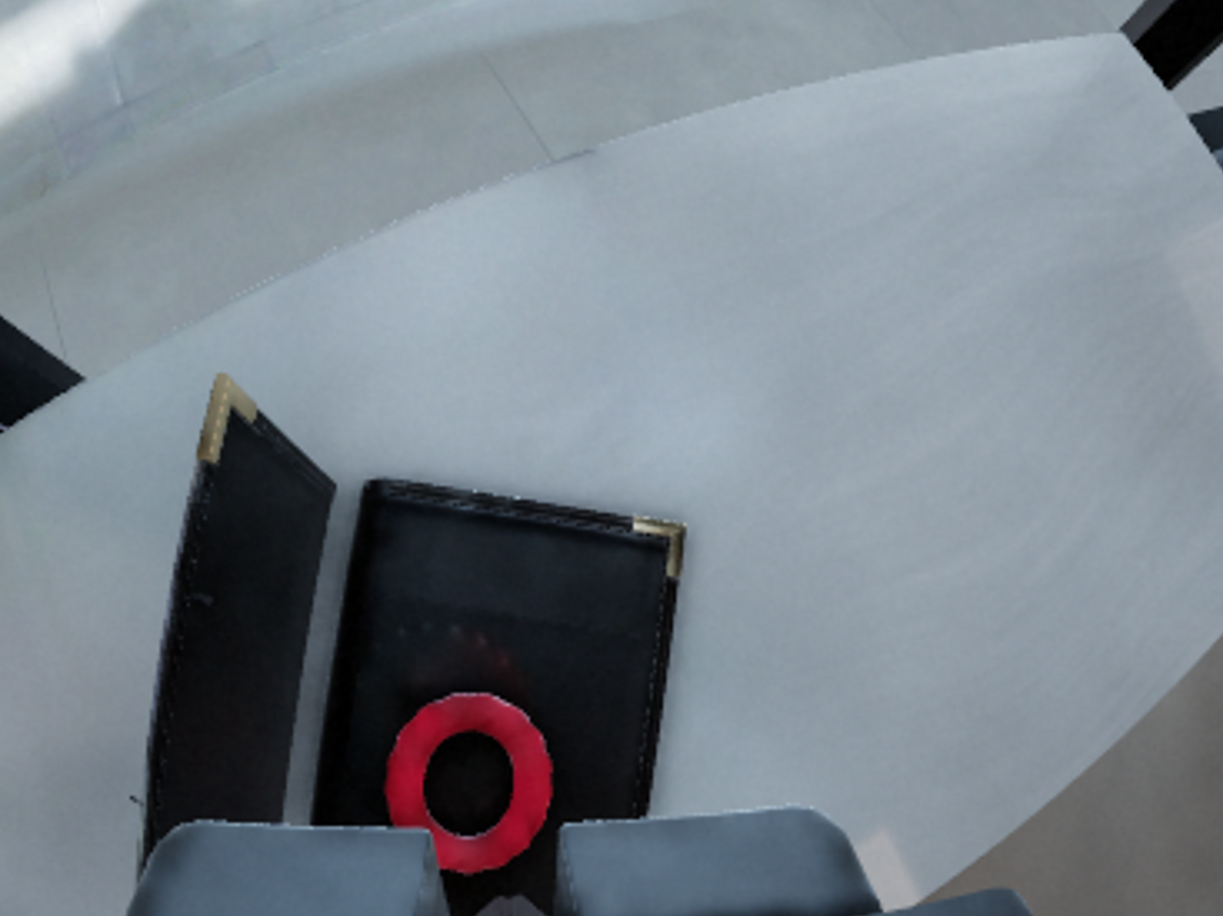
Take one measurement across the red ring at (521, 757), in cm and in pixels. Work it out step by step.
Real size ≈ 7.4 cm
Opposite edges: (409, 723), (532, 836)
Apparent size = √((532 − 409)² + (836 − 723)²) = 167 px
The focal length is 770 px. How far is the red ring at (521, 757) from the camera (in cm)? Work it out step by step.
Distance = focal length × real size / apparent size = 770 × 7.4 / 167 = 34.1 cm
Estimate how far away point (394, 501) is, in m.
0.36
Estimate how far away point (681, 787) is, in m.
0.35
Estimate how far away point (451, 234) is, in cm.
38.5
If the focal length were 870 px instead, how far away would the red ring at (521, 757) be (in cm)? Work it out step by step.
Distance = focal length × real size / apparent size = 870 × 7.4 / 167 = 38.6 cm
